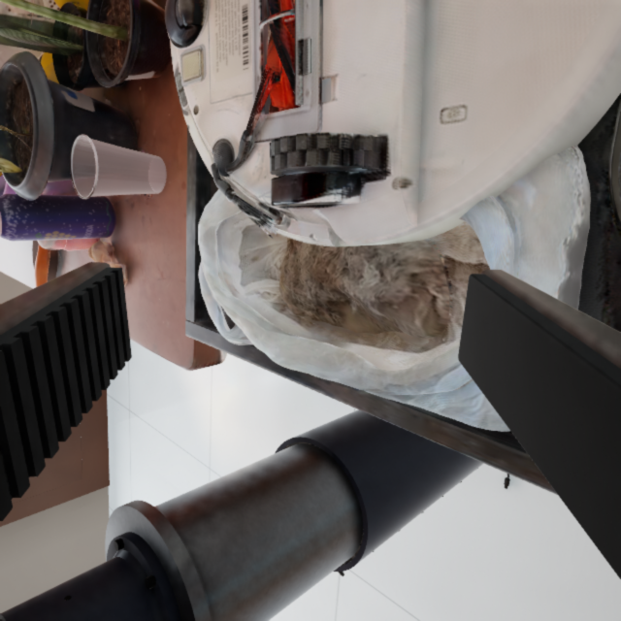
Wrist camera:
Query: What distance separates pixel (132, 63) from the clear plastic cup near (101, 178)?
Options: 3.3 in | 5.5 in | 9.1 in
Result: 5.5 in
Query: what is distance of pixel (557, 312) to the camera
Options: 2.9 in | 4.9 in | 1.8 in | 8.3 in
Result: 2.9 in
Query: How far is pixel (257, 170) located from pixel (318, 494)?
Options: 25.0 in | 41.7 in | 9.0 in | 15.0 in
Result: 15.0 in
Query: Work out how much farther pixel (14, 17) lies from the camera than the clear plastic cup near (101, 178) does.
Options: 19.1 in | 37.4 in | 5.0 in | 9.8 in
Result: 5.0 in
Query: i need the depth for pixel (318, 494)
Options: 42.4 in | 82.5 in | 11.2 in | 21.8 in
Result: 21.8 in
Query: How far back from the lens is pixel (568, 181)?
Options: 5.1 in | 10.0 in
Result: 10.0 in
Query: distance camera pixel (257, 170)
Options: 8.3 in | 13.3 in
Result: 13.3 in
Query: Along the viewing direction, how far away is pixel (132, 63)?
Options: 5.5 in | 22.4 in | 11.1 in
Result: 22.4 in
